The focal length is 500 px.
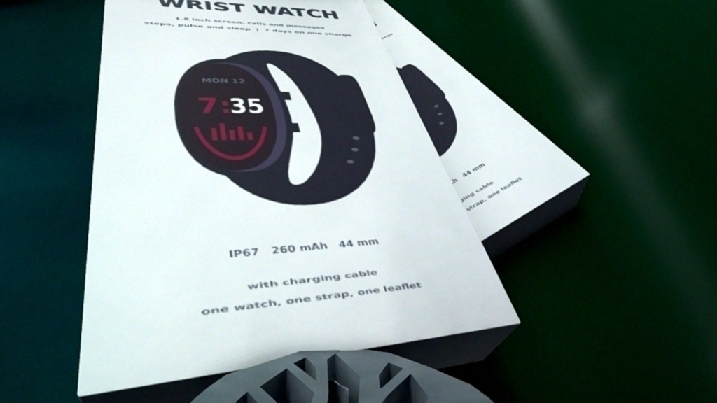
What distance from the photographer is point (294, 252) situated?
0.406 feet

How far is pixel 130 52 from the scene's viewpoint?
0.158m

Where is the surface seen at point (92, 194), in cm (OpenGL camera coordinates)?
(-6.4, 0.2, -12.1)

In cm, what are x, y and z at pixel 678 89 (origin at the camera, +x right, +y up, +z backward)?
(16.0, 5.6, -25.2)

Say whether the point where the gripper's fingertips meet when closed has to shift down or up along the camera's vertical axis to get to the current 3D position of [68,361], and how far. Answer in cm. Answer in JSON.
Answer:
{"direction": "down", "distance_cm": 2.2}

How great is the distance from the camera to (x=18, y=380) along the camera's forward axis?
0.195m

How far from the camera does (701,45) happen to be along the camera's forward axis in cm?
26.8

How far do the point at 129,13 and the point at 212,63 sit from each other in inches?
1.42

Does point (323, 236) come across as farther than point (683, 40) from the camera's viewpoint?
No

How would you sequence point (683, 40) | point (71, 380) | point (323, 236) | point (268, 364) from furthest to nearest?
point (683, 40) → point (71, 380) → point (323, 236) → point (268, 364)

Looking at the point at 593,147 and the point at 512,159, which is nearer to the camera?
the point at 512,159

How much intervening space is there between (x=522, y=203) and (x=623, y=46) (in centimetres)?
14.1

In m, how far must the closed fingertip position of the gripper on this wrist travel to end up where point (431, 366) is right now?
0.029

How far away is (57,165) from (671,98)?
31.3cm

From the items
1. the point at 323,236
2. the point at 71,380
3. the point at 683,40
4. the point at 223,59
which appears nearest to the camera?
the point at 323,236

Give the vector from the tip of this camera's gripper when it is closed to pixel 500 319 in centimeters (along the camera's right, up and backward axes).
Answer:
(3.9, 1.2, -0.8)

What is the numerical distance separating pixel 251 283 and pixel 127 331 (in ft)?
0.088

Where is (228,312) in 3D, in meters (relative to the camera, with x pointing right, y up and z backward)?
(-0.028, -0.024, -0.110)

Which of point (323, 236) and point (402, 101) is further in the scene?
point (402, 101)

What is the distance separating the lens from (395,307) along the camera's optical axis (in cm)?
12.0

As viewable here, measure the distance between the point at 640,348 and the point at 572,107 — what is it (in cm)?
12.3

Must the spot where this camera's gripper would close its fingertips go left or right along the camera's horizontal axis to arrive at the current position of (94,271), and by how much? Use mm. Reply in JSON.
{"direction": "left", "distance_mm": 53}

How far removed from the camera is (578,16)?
29.2 centimetres

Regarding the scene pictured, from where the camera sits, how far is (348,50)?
187mm

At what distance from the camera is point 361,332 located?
11.4 centimetres

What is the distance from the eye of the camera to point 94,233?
0.376 feet

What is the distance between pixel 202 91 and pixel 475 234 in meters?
0.092
